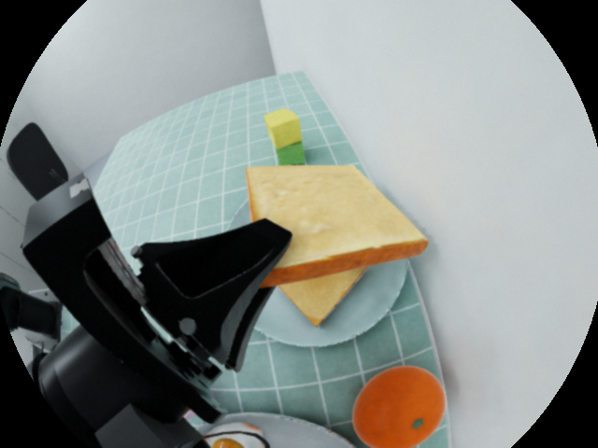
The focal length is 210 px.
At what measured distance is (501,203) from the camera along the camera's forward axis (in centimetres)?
7.3

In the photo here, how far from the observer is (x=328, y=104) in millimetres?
359

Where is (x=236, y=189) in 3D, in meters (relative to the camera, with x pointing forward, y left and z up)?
(0.273, 0.083, 0.047)

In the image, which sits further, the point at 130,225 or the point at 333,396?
the point at 130,225

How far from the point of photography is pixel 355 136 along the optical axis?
0.28 meters

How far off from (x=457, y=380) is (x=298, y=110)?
0.44 metres

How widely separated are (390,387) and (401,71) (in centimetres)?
22.8

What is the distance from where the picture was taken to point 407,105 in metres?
0.13

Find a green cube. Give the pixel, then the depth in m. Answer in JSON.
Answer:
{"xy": [296, 155], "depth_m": 0.265}

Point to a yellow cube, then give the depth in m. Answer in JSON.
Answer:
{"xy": [277, 124], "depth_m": 0.221}

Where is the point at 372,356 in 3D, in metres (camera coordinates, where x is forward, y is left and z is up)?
(0.158, -0.066, -0.119)

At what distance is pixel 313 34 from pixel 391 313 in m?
0.45

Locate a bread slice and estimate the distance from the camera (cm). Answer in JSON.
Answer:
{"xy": [361, 235], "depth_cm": 12.7}

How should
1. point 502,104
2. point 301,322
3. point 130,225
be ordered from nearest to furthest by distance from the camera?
point 502,104, point 301,322, point 130,225

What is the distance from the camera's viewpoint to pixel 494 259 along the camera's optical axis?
82mm

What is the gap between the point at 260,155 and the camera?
300 mm

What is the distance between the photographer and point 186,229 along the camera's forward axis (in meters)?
0.25

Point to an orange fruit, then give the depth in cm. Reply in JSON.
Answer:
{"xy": [416, 409], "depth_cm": 8.2}

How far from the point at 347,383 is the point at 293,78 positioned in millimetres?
577

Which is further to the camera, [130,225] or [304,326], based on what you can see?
[130,225]

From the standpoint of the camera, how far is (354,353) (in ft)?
0.53
